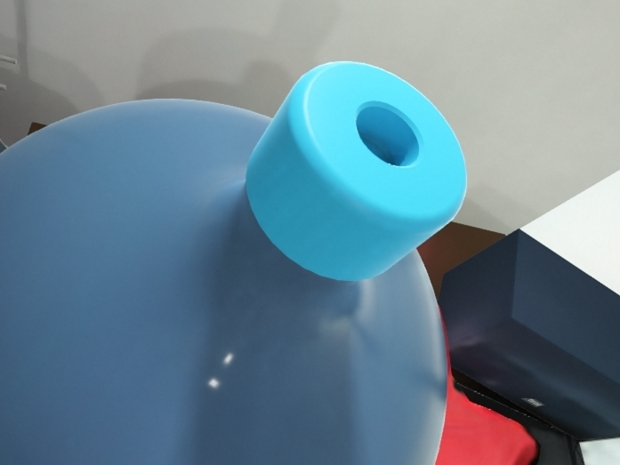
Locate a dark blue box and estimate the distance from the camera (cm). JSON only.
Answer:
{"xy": [506, 344], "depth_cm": 59.7}

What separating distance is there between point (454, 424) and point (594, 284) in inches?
11.46

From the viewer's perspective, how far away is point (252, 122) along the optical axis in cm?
25.7

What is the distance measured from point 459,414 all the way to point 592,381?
0.18 meters

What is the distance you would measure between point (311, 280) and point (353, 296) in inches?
1.96

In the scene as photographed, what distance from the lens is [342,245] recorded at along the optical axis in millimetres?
119

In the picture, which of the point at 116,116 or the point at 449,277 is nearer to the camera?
the point at 116,116

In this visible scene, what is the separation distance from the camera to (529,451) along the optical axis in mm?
611

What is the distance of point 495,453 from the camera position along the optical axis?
1.900 feet

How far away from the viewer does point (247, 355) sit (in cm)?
16.5

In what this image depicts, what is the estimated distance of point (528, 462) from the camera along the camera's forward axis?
605mm

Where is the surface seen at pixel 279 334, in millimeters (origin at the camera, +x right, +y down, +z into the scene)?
(-11, 36, 164)

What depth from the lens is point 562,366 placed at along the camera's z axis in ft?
1.95

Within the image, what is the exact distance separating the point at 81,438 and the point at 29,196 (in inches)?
3.81

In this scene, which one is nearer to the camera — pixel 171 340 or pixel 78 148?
pixel 171 340

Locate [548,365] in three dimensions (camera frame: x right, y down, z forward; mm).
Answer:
(310, 174, 602)

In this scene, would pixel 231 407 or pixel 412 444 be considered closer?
pixel 231 407

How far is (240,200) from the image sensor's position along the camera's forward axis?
0.15 m
